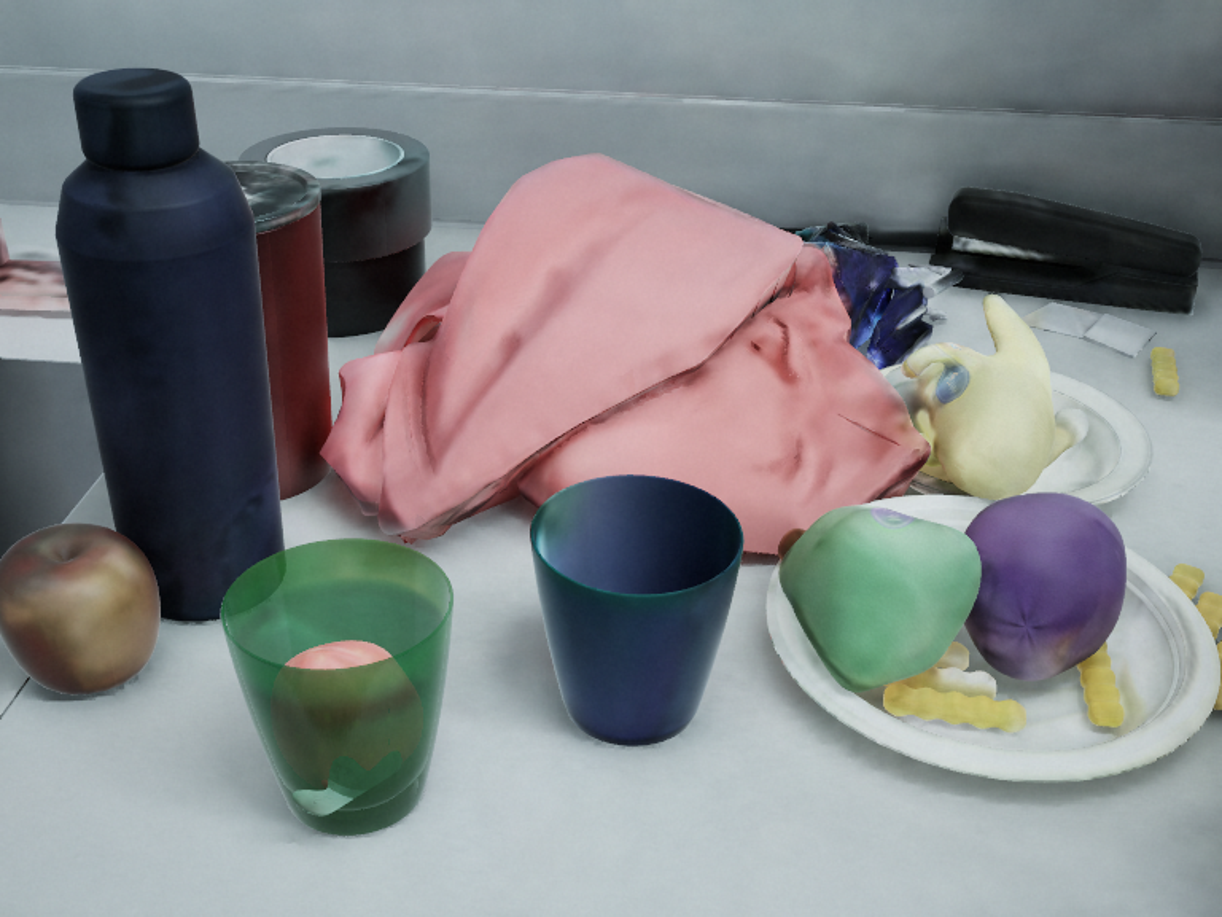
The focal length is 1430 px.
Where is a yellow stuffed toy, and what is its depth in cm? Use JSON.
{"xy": [949, 406], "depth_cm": 67.4}
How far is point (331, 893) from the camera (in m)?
0.48
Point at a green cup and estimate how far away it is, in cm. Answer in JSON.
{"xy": [385, 728], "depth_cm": 46.9}
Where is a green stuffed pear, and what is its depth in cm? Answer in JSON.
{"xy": [839, 578], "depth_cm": 52.8}
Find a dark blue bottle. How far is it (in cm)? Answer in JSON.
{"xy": [158, 333], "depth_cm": 53.6}
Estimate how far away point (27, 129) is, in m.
1.00
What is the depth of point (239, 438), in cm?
57.3
